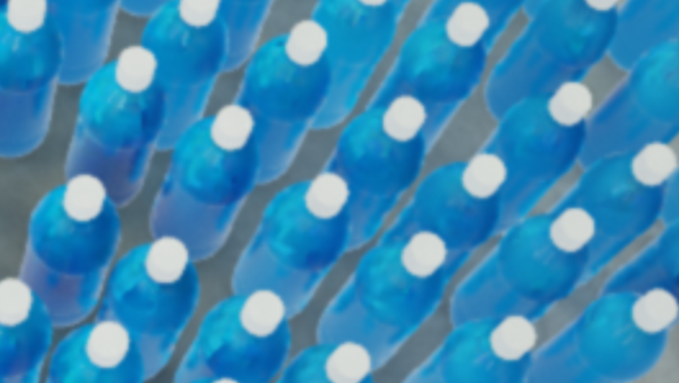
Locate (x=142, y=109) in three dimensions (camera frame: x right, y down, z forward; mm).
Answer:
(-166, -70, 1483)

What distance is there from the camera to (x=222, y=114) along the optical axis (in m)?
1.448

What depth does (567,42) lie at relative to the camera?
1629mm

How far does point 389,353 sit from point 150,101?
0.327 meters

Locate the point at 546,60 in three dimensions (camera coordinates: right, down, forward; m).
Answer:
(0.193, -0.123, 1.664)

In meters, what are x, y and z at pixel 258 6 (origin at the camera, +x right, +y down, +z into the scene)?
(-0.074, -0.170, 1.617)

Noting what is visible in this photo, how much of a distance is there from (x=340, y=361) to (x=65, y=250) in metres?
0.245

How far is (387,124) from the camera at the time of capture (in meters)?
1.498

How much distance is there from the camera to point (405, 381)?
1.636 metres

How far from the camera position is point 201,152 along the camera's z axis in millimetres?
1479

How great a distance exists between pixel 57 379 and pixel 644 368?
504 millimetres

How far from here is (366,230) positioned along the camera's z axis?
5.412 feet

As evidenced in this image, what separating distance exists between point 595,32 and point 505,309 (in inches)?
10.48

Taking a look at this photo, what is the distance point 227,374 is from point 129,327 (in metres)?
0.090

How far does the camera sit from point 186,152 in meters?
1.492

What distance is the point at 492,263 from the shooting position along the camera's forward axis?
5.194 ft

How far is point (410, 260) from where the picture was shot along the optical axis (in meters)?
1.449

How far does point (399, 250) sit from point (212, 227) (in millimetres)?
190

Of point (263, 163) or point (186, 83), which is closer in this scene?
point (186, 83)
